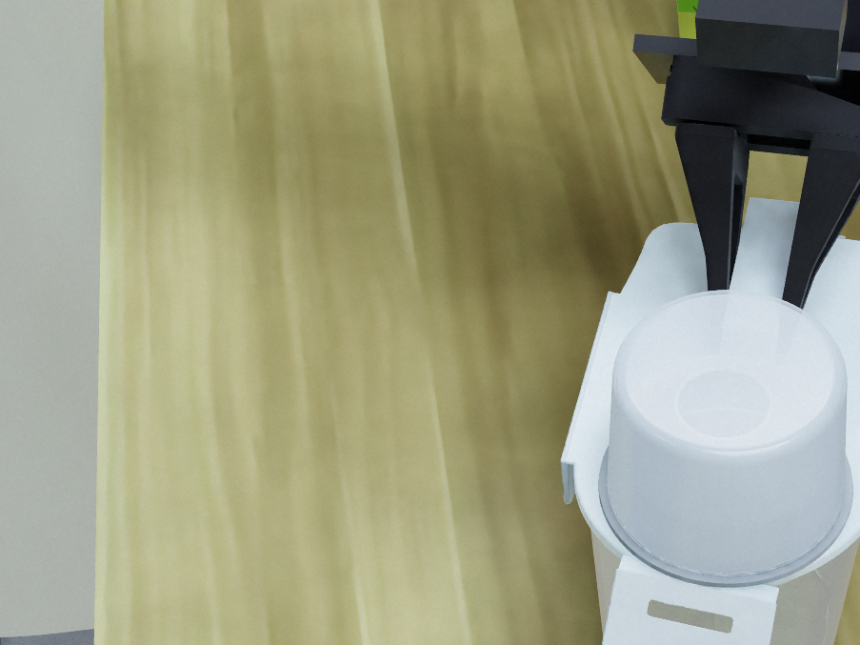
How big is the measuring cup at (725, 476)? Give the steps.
True size ≈ 9.6 cm
Opposite edges: (725, 289), (725, 587)
Apparent size = 587 - 289 = 298 px
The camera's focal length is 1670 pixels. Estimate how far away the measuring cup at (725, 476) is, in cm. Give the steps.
Distance = focal length · true size / apparent size = 1670 · 9.6 / 298 = 53.8 cm
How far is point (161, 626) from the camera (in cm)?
74.3
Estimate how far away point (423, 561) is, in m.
0.753
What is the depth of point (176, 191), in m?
0.930
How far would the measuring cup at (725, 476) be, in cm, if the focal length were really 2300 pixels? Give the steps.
Distance = focal length · true size / apparent size = 2300 · 9.6 / 298 = 74.1 cm
